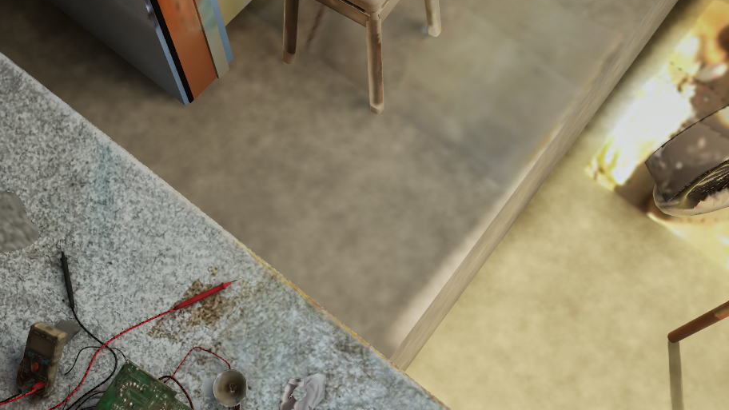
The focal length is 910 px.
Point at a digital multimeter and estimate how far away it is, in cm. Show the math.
Position in the image: (40, 358)
Edge pixels: (29, 380), (58, 322)
Size in pixels = sqrt((58 - 29)^2 + (380 - 322)^2) = 65 px
Actual size ≈ 10.8 cm
Depth = focal length * actual size / size in pixels = 910 * 10.8 / 65 = 151.2 cm
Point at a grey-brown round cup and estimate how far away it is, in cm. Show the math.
Position in the image: (227, 384)
Edge pixels: (230, 369), (230, 406)
Size in pixels = 406 - 369 = 37 px
Actual size ≈ 5.8 cm
Depth = focal length * actual size / size in pixels = 910 * 5.8 / 37 = 142.6 cm
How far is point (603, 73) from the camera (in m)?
2.559
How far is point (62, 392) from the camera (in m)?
1.493
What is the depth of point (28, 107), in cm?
170.5
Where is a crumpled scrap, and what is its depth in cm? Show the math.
Position in the image: (311, 401)
Edge pixels: (282, 392), (319, 402)
Size in pixels = sqrt((319 - 282)^2 + (402 - 392)^2) = 38 px
Actual size ≈ 6.3 cm
Depth = focal length * actual size / size in pixels = 910 * 6.3 / 38 = 150.9 cm
